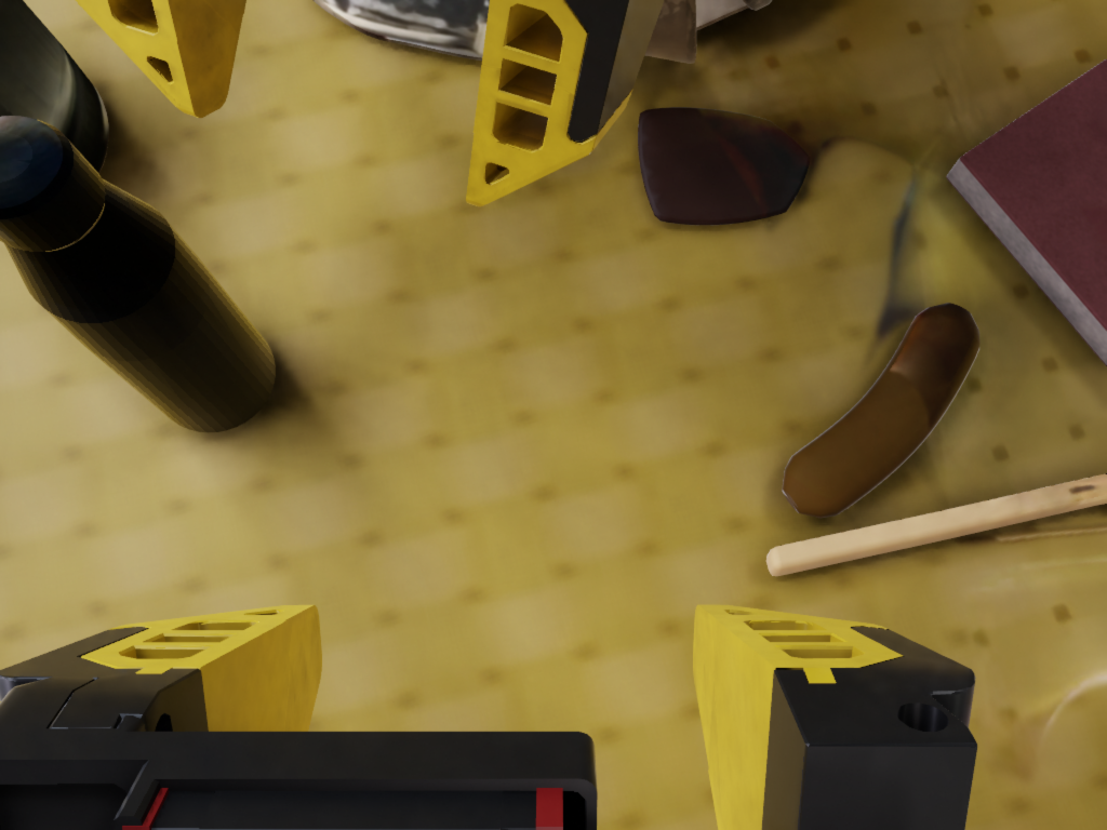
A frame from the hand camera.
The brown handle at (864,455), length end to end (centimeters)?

around 7 cm

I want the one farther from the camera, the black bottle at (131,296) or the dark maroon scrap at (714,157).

the dark maroon scrap

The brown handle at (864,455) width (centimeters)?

around 2 cm

